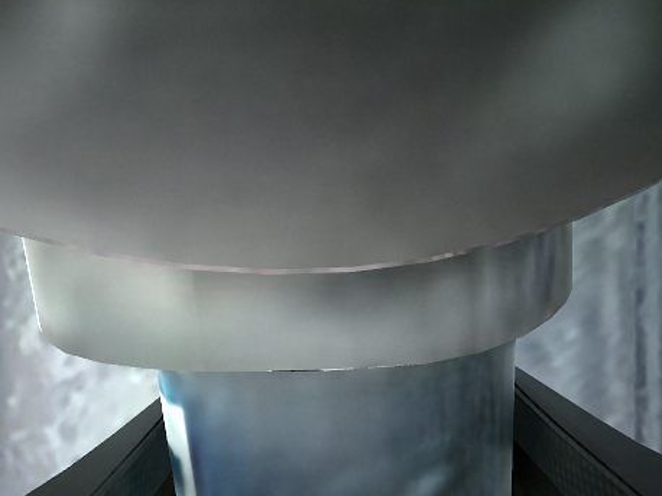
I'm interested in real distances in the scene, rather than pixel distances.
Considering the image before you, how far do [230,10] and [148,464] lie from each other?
0.225 feet

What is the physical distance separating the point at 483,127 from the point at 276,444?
0.046 meters

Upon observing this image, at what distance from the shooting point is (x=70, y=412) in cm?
20.9

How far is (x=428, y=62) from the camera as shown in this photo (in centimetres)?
2.1

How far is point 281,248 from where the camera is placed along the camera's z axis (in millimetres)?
22

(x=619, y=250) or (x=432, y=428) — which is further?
(x=619, y=250)

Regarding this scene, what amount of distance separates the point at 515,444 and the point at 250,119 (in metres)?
0.090

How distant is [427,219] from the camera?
0.023m

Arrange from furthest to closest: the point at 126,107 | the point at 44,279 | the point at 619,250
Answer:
the point at 619,250, the point at 44,279, the point at 126,107

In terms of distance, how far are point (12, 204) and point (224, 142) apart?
0.033ft

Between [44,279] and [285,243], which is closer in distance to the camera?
[285,243]

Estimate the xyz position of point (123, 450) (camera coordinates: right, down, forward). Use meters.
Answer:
(-0.031, 0.030, 0.066)

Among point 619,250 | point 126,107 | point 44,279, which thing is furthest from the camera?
point 619,250

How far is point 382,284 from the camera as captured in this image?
0.038 metres

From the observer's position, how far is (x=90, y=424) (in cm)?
20.9

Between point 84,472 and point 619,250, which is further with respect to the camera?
point 619,250

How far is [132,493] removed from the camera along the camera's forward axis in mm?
62

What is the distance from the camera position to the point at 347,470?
0.178 feet

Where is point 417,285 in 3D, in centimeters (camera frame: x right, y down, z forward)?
(0.7, 0.3, 3.8)

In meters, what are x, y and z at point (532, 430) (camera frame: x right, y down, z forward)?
(0.033, 0.030, 0.072)

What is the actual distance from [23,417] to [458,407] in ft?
0.763

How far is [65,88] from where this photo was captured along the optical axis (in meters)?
0.019
